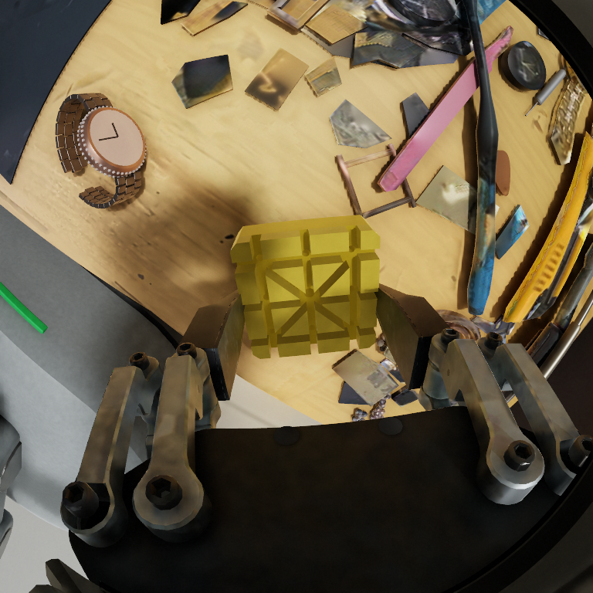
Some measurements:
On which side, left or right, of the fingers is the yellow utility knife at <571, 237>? Should be right.
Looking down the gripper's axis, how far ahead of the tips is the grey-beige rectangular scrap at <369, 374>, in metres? Approximately 0.02 metres.
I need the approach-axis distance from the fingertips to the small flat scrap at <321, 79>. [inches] Roughly 1 inch.
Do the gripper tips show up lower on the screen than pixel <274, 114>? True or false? True.
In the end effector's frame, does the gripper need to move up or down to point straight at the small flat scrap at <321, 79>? For pointing at the small flat scrap at <321, 79>, the required vertical shift in the gripper frame is up.
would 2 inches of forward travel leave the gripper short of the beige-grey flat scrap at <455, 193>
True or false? false
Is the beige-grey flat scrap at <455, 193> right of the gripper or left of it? It's right for the beige-grey flat scrap at <455, 193>.
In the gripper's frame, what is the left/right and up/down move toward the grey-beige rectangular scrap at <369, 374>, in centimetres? Go 4 centimetres to the right and 7 centimetres down.
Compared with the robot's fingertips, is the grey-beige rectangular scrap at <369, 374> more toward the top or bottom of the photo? The grey-beige rectangular scrap at <369, 374> is closer to the bottom edge than the robot's fingertips.
